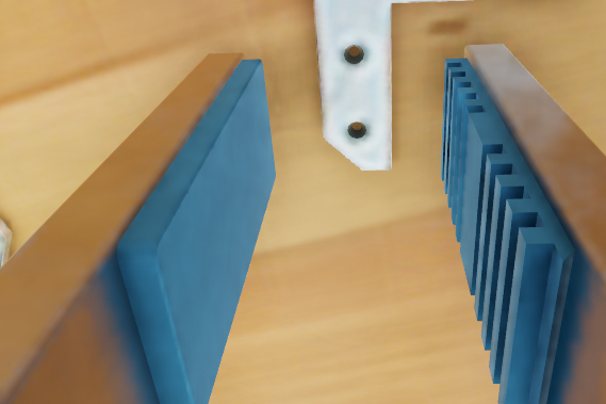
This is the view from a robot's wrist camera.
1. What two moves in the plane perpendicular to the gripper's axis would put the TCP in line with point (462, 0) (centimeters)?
1.7 to the right, then 1.6 up
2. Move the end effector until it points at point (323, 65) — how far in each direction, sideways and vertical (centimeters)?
0.6 to the left, then 0.5 up
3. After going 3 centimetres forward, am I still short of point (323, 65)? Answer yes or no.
No.
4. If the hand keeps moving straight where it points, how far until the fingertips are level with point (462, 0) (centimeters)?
1.2
